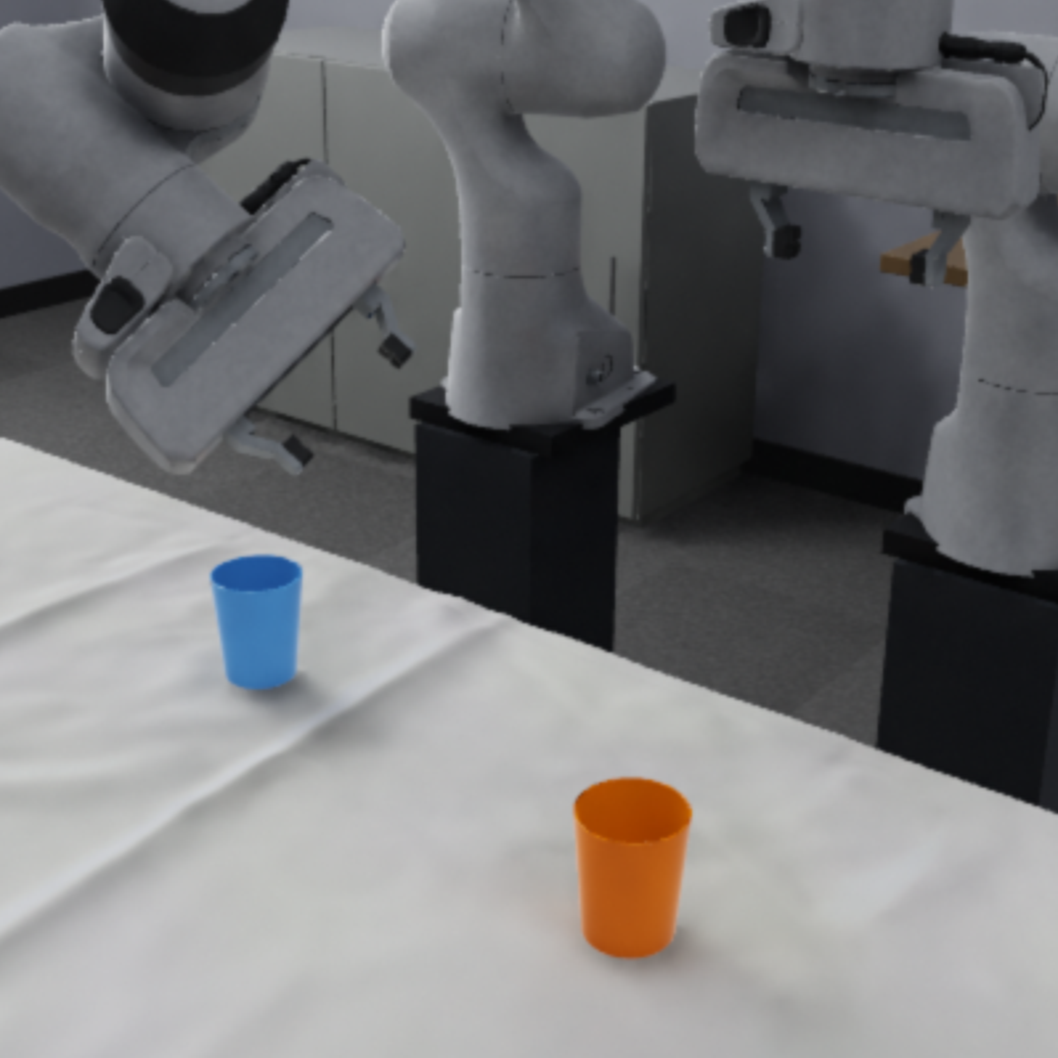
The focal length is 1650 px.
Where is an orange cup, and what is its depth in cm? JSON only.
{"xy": [643, 910], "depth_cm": 87.9}
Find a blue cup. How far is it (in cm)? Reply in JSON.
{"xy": [258, 603], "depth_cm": 111.8}
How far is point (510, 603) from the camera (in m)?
1.547
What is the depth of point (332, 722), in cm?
111.0
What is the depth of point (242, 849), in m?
0.981
